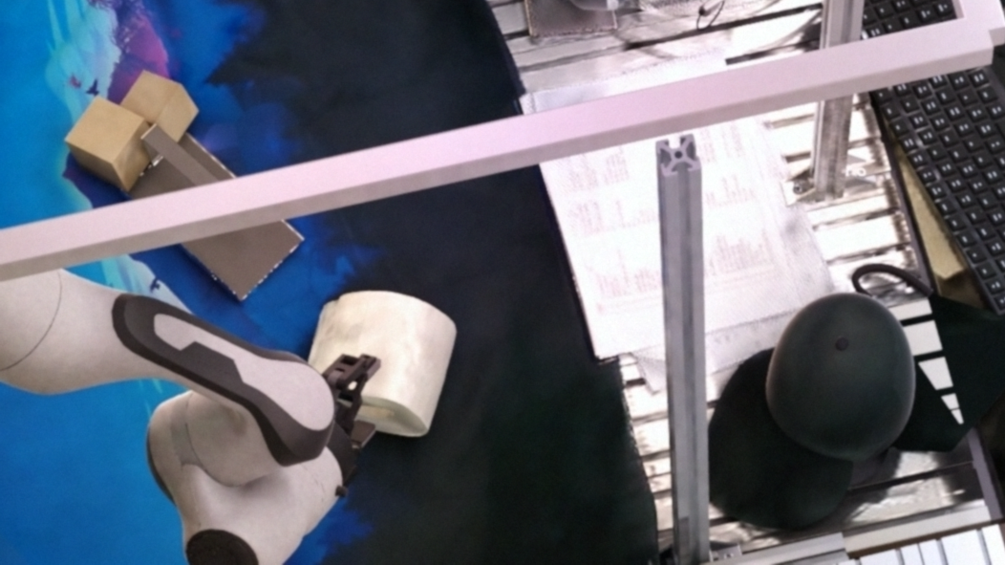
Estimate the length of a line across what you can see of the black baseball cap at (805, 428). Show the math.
Real span: about 33.2 cm
Opposite edges: (711, 496), (977, 307)
Apparent span = sqrt((977 - 711)^2 + (496 - 307)^2) = 326 px
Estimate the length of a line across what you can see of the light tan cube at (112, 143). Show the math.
Real span: about 8.4 cm
Opposite edges: (75, 125), (148, 161)
Apparent span = sqrt((148 - 75)^2 + (161 - 125)^2) = 81 px
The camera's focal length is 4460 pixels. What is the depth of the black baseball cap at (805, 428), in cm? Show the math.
Distance from the camera = focal length * real span / apparent span = 4460 * 33.2 / 326 = 454.2 cm
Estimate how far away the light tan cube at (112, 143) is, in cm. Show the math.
Distance from the camera = focal length * real span / apparent span = 4460 * 8.4 / 81 = 462.5 cm
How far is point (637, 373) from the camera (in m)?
4.398
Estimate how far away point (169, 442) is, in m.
4.014
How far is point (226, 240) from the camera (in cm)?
446.3
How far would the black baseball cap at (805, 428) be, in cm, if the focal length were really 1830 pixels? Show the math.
Distance from the camera = focal length * real span / apparent span = 1830 * 33.2 / 326 = 186.4 cm
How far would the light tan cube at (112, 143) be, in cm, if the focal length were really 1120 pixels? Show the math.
Distance from the camera = focal length * real span / apparent span = 1120 * 8.4 / 81 = 116.1 cm
